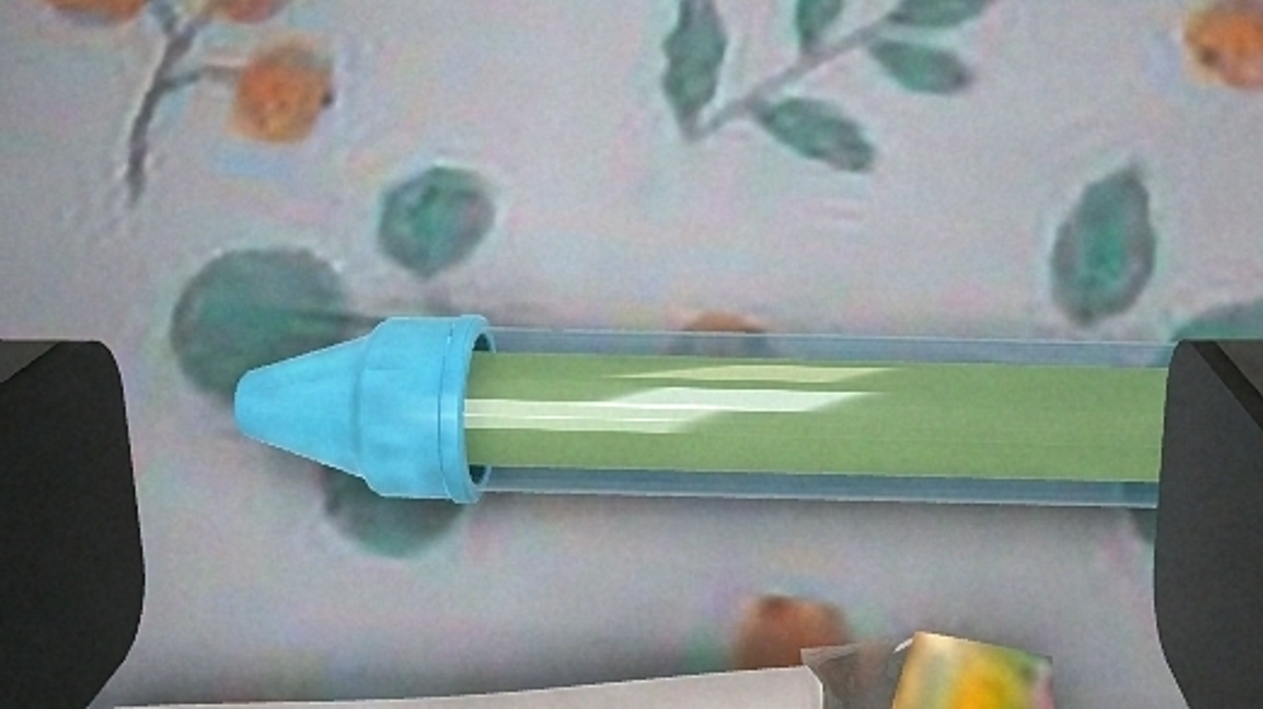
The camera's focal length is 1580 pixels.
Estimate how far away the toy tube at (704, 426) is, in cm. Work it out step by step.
True span ~ 2.8 cm
Opposite edges: (704, 495), (705, 332)
Span in pixels = sqrt((705 - 704)**2 + (495 - 332)**2) = 163 px
Distance from the camera = focal length * true span / span in pixels = 1580 * 2.8 / 163 = 27.1 cm
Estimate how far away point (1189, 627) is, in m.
0.10
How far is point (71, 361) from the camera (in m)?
0.10
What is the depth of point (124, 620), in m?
0.10
